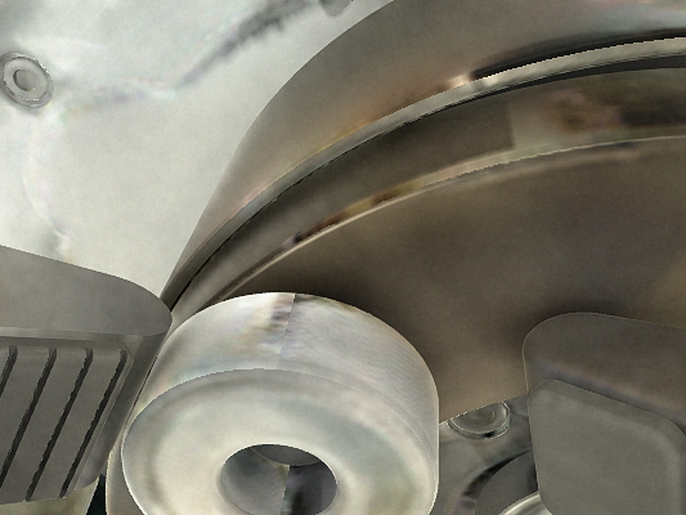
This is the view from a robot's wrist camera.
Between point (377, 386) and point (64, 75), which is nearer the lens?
point (377, 386)
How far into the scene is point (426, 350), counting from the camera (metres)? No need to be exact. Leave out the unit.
0.11
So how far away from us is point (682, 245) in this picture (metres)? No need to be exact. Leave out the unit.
0.09
